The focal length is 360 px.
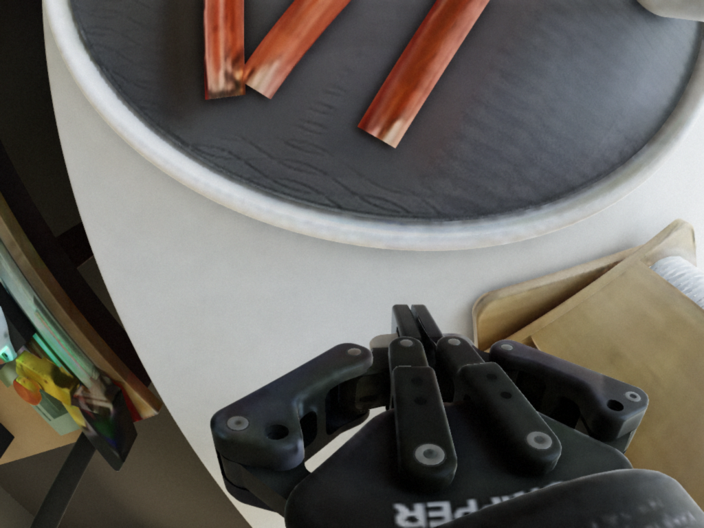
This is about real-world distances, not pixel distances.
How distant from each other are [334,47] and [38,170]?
1.530 m

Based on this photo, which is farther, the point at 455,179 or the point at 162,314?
the point at 162,314

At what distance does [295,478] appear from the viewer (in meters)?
0.072

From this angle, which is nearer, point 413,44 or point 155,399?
point 413,44

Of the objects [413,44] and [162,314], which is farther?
[162,314]

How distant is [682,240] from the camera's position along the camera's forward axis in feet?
0.601

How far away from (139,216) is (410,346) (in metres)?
0.190

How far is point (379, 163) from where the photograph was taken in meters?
0.175

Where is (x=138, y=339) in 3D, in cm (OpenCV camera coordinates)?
(-16.8, 6.0, 25.0)

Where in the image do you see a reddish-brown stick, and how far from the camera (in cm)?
[425,68], 15.1 cm

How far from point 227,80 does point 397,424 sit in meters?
0.161

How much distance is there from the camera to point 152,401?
0.487 meters

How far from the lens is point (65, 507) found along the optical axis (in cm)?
35.5

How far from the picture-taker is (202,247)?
0.714ft

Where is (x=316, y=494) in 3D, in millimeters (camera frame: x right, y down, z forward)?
(-7, 45, 61)

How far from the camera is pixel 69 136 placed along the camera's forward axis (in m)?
0.181

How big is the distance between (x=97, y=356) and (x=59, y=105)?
0.402 meters

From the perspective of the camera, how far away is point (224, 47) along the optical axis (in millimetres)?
144
